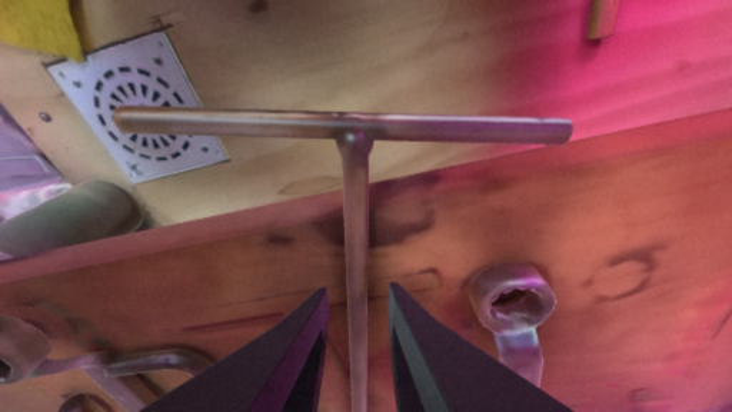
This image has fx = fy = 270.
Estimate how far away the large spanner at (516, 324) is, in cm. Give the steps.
True size: about 2.6 cm
Opposite edges: (494, 336), (554, 306)
Apparent size = sqrt((554 - 494)^2 + (336 - 306)^2) = 67 px
Depth = focal length * true size / apparent size = 270 * 2.6 / 67 = 10.5 cm
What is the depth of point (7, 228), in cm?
28.9
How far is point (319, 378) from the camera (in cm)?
8.4
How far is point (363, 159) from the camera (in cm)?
7.6
